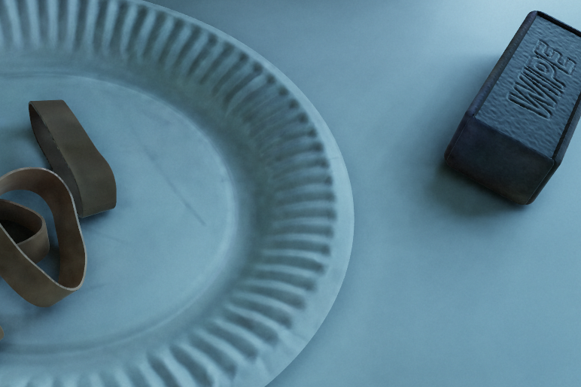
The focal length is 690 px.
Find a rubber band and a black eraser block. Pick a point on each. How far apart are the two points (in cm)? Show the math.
Rubber band: pixel (92, 176), depth ≈ 25.3 cm
Black eraser block: pixel (495, 132), depth ≈ 31.2 cm
Gap across the image ≈ 16.4 cm
Depth gap = 31.2 - 25.3 = 5.9 cm
Straight-line distance = √(gap across the image² + depth gap²) = √(16.4² + 5.9²) = 17.4 cm
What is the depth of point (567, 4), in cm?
47.1
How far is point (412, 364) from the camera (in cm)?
26.1
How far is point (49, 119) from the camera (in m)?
0.265
